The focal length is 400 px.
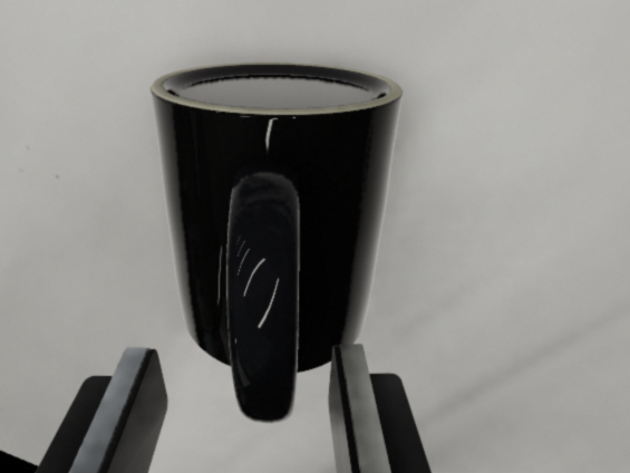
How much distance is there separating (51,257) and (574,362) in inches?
12.59

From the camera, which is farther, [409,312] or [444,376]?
[444,376]

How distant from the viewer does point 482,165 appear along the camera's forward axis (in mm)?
190

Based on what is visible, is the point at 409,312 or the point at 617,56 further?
the point at 409,312

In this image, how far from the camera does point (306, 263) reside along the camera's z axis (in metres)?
0.122

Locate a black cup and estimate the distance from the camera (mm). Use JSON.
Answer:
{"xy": [308, 175], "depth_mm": 107}

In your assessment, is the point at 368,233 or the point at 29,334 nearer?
the point at 368,233

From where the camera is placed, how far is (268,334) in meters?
0.080

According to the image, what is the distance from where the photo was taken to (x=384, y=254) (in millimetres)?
217

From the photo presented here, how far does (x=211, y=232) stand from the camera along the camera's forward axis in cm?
11.8

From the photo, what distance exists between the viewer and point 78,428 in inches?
2.67

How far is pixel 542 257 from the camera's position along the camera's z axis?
0.709ft

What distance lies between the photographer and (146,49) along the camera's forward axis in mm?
163

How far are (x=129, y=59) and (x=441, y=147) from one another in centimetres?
14.3

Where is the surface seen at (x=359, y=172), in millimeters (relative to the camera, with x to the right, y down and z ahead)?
(12, -18, 115)

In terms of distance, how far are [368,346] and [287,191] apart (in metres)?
0.190

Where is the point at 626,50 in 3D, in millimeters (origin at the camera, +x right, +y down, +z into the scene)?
(120, -72, 165)

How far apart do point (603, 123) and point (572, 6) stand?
51 mm
